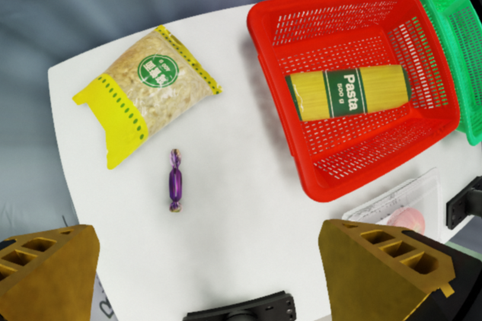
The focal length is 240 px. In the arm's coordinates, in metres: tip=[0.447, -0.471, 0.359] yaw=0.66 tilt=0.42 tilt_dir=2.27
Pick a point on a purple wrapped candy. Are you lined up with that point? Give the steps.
Purple wrapped candy: at (177, 193)
Where the gripper would land: (211, 167)
Offset right in the picture ≈ -0.052 m
Offset up in the picture ≈ -0.036 m
Picture right, in the arm's axes = (cos(yaw), sin(yaw)) = (cos(0.66), sin(0.66)) = (0.790, 0.613)
Picture up, in the arm's axes = (-sin(yaw), cos(yaw)) = (-0.613, 0.790)
Move = offset right × picture right + offset up × picture up = -0.052 × (0.790, 0.613) + (-0.036) × (-0.613, 0.790) = (-0.019, -0.060) m
New position = tip + move = (0.447, -0.471) + (-0.019, -0.060) = (0.428, -0.531) m
Length of the move = √((-0.019)² + (-0.060)²) = 0.063 m
Lined up (within 0.02 m)? 0.063 ≥ 0.02, so no
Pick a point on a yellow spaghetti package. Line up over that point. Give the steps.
Yellow spaghetti package: at (390, 89)
Where the gripper would land: (211, 167)
Offset right in the picture ≈ 0.313 m
Offset up in the picture ≈ 0.120 m
Picture right, in the arm's axes = (cos(yaw), sin(yaw)) = (cos(0.66), sin(0.66)) = (0.790, 0.613)
Picture up, in the arm's axes = (-sin(yaw), cos(yaw)) = (-0.613, 0.790)
Move = offset right × picture right + offset up × picture up = 0.313 × (0.790, 0.613) + 0.120 × (-0.613, 0.790) = (0.174, 0.287) m
New position = tip + move = (0.447, -0.471) + (0.174, 0.287) = (0.621, -0.184) m
Length of the move = √(0.174² + 0.287²) = 0.336 m
Lined up before moving (within 0.02 m)? 0.336 ≥ 0.02, so no
